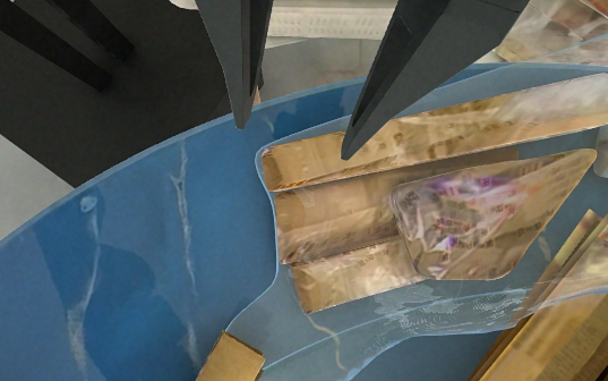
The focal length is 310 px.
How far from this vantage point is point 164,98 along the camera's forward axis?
29.65 inches

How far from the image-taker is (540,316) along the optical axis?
8.24 inches

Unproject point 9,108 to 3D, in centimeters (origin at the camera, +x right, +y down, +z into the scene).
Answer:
(-74.7, -20.8, 73.5)

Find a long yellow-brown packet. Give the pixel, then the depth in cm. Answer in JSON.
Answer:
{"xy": [225, 370], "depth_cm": 20.2}

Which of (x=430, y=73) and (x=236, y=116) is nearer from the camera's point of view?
(x=430, y=73)

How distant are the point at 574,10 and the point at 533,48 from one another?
122mm

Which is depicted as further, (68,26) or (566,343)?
(68,26)

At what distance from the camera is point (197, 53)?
764 millimetres

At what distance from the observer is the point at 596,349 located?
0.20 meters

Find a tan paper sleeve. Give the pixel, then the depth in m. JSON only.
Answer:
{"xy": [309, 286], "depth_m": 0.230}

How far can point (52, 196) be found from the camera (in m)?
0.97

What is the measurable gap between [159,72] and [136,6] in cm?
18.9

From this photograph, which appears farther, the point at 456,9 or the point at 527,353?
the point at 527,353

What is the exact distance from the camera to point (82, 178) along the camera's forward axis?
2.403 feet

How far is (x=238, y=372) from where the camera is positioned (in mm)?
203

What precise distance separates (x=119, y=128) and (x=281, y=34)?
18.64 inches

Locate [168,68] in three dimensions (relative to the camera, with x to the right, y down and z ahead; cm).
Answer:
(-34.8, -31.0, 75.8)

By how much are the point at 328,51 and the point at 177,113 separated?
1.860ft

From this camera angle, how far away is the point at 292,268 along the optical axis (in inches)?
9.18
